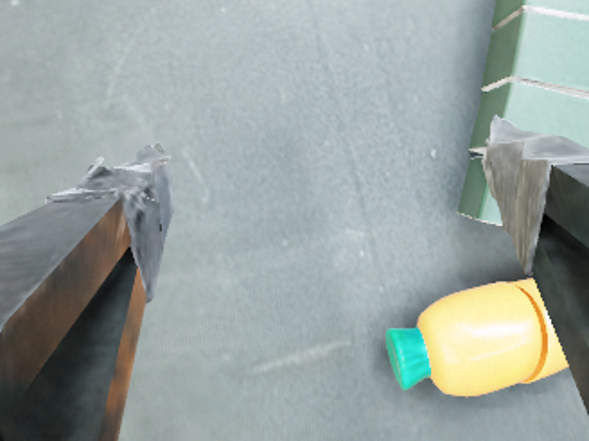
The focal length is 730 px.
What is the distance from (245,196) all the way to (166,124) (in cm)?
3.8

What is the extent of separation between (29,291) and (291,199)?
0.595 feet

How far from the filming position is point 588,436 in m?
0.271

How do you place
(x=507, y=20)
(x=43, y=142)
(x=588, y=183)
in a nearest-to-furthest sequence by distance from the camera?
1. (x=588, y=183)
2. (x=507, y=20)
3. (x=43, y=142)

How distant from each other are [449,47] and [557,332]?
0.158 metres

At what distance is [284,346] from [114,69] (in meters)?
0.118

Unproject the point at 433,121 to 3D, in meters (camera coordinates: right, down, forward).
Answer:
(0.050, -0.036, 0.262)

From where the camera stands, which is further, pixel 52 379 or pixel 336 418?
pixel 336 418

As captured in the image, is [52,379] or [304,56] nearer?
[52,379]

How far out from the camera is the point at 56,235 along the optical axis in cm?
10.3

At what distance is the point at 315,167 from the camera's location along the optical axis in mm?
263

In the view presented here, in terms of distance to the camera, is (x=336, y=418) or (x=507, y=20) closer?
(x=507, y=20)

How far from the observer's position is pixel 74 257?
3.87 inches

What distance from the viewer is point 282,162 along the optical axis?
0.263 meters

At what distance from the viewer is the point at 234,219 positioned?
0.866 feet

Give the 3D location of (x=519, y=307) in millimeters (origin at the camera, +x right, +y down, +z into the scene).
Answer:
(74, 28, 236)

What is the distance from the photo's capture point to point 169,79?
0.260m

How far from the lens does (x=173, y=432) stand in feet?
0.884

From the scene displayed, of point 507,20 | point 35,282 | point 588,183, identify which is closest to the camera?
point 35,282

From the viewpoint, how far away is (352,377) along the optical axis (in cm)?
26.8

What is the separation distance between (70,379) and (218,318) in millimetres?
151

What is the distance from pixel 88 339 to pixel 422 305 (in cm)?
16.8

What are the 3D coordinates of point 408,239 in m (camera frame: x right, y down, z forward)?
(0.042, 0.007, 0.265)
